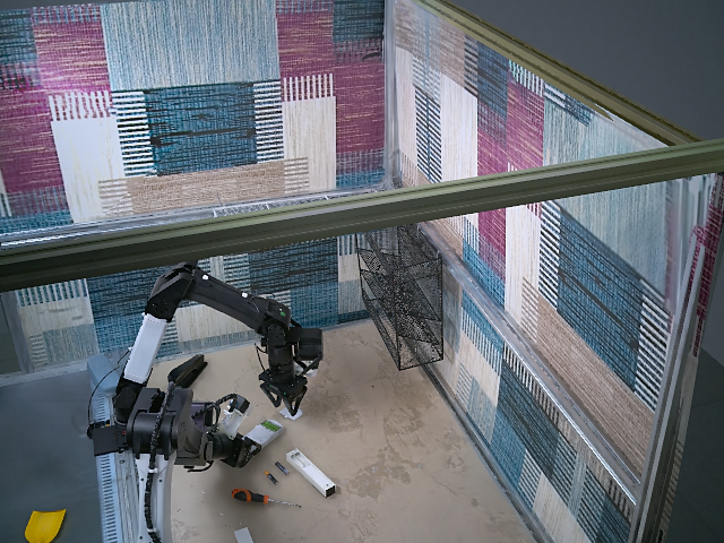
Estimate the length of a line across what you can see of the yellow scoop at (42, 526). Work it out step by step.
Physical size ≈ 6.9 cm
Edges: (27, 526), (60, 526)
Size in the image = 60 - 27 = 33 px
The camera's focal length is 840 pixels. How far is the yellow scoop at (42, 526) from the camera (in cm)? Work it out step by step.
Distance from the camera = focal length × physical size / size in the image = 840 × 6.9 / 33 = 175.6 cm
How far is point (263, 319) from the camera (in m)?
1.844
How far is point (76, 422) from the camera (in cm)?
204.5
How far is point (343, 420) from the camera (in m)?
2.037
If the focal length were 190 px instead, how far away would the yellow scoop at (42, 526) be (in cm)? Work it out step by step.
Distance from the camera = focal length × physical size / size in the image = 190 × 6.9 / 33 = 39.7 cm
